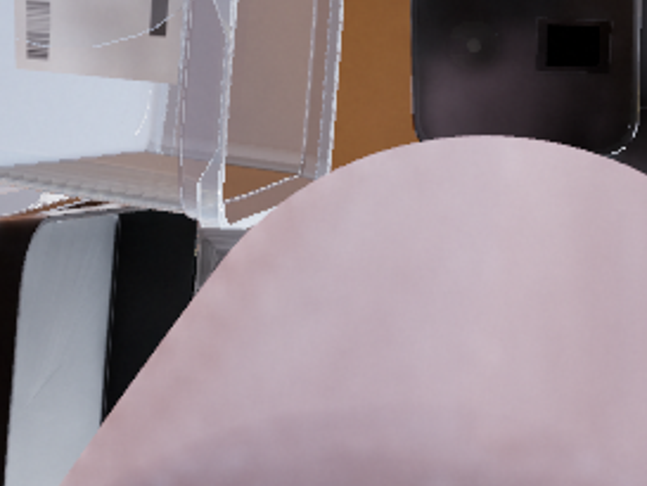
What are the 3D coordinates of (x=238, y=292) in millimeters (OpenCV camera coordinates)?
(-7, 4, 101)

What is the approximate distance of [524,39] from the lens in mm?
242

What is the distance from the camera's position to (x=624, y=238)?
0.105 meters

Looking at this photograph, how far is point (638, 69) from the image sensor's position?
24.2 cm

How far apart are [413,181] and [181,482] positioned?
5.9 centimetres

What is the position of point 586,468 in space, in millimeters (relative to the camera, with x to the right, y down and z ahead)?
(13, 11, 62)

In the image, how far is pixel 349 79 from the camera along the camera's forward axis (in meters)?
0.918

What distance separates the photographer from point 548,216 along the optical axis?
0.105 metres

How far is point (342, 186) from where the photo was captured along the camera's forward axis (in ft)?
0.422

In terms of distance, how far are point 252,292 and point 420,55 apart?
6.12 inches

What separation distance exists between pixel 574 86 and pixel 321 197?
0.418 feet

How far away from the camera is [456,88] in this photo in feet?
0.807

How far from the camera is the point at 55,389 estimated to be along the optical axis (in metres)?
0.614

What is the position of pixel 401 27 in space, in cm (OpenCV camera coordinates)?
(5.5, -15.2, 91.1)

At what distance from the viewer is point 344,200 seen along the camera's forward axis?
0.392 feet
